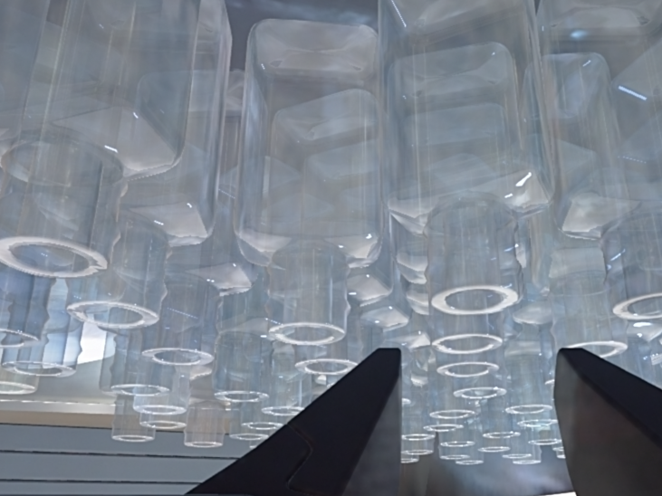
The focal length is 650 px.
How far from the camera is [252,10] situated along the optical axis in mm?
171

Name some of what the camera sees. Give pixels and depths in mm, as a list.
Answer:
- clear bottle (474, 145): 125 mm

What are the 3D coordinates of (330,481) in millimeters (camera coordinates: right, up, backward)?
(0, -23, -62)

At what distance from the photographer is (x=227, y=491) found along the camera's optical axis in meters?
0.061

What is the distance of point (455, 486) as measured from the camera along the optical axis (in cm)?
145.3

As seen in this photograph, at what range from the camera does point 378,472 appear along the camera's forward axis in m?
0.079

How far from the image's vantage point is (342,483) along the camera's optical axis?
6.2cm

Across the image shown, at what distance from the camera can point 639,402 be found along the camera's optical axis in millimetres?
78

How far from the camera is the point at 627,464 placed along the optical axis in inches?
2.93

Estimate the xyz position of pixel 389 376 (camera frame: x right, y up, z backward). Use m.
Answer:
(0.009, -0.019, -0.092)

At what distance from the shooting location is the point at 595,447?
0.084m
